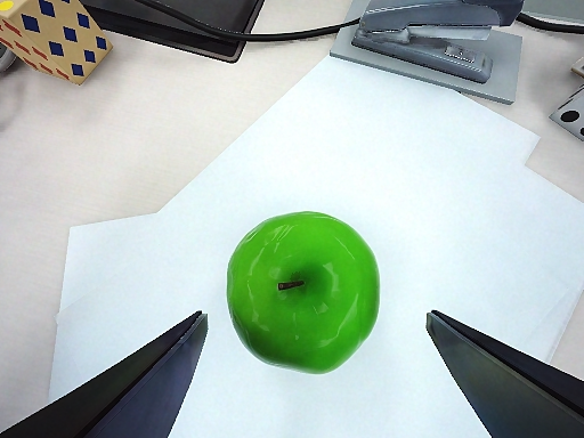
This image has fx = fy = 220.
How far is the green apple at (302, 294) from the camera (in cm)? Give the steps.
Physical size: about 6.8 cm
Endpoints: (297, 371), (308, 211)
Apparent size = sqrt((308 - 297)^2 + (371 - 211)^2) = 160 px
Distance = focal length * physical size / apparent size = 220 * 6.8 / 160 = 9.3 cm
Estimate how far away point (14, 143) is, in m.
0.194
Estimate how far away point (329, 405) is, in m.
0.137
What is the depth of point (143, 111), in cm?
20.3
